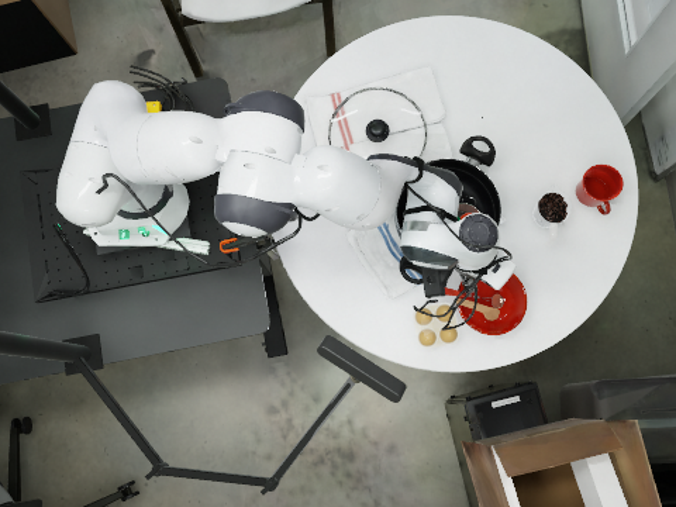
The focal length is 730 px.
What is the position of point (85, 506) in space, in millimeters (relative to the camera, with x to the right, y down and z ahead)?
(-777, 777, 2253)

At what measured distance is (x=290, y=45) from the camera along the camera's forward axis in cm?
264.2

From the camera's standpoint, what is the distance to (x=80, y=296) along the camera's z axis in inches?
62.41

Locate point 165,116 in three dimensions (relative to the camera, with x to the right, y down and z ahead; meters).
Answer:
(-0.251, -0.200, 1.068)

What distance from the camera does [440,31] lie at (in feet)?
6.166

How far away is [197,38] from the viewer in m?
2.660

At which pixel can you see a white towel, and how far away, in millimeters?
(417,86), 1845 millimeters

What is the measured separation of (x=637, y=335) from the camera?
2.400m

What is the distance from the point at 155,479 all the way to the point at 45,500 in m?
0.360

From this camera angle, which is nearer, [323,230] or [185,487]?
[323,230]

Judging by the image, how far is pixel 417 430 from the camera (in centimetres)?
236.3

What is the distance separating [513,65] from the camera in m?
1.854

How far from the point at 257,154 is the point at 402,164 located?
27.7cm

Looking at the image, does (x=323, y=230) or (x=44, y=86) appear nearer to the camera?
(x=323, y=230)

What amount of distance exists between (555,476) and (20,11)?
2.115 m

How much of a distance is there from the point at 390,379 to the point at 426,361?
1.387 ft

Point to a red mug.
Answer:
(604, 176)

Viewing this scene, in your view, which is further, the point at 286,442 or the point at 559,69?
the point at 286,442

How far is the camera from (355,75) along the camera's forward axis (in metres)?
1.866
